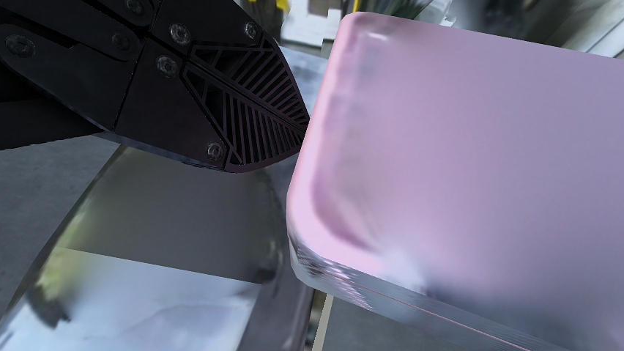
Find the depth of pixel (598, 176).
approx. 8 cm
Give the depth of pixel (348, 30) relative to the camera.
approx. 10 cm
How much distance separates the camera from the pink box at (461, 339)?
approx. 10 cm
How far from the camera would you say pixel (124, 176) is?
approx. 20 cm
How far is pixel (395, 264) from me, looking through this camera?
approx. 6 cm
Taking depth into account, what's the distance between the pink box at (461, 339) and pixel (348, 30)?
approx. 13 cm
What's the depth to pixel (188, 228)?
approx. 19 cm
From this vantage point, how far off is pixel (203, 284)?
approx. 17 cm
